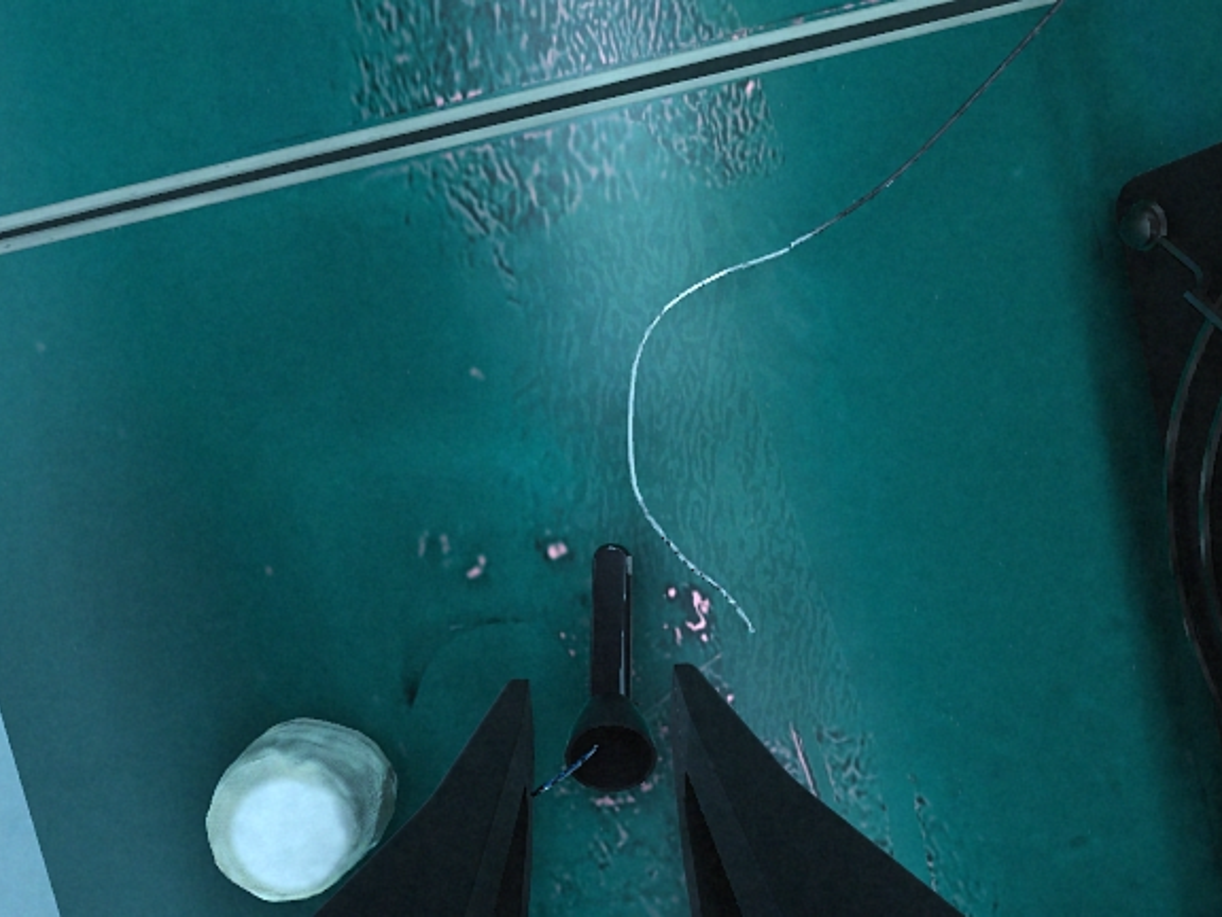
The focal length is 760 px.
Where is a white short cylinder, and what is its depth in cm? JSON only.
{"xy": [306, 837], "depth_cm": 11.2}
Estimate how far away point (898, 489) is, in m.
0.119
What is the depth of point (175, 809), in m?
0.126
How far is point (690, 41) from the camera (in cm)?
11.4
